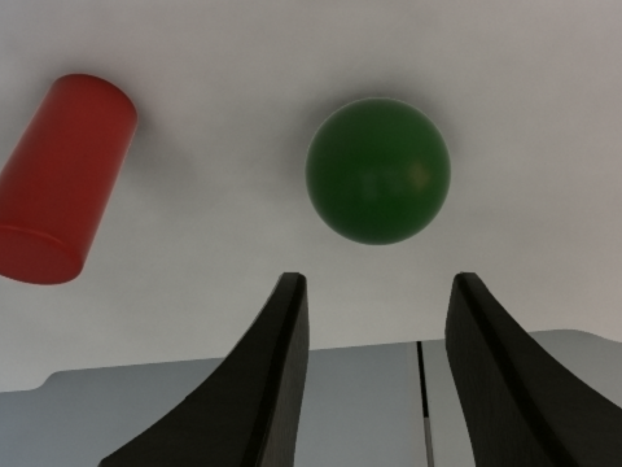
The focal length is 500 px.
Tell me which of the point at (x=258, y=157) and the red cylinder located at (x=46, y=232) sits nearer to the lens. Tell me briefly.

The red cylinder located at (x=46, y=232), I think.

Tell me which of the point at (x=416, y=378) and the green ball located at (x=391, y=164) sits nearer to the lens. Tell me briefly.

The green ball located at (x=391, y=164), I think.

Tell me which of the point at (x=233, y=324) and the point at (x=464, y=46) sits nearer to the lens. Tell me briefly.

The point at (x=464, y=46), I think.

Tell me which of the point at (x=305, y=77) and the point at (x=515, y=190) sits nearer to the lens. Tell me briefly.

The point at (x=305, y=77), I think.

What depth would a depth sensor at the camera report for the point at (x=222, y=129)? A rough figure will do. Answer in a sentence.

The depth is 17 centimeters.

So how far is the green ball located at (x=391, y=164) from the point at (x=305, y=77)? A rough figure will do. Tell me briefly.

Around 4 centimeters.

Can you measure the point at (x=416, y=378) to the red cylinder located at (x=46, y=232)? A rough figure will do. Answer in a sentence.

I'd say 25 centimeters.

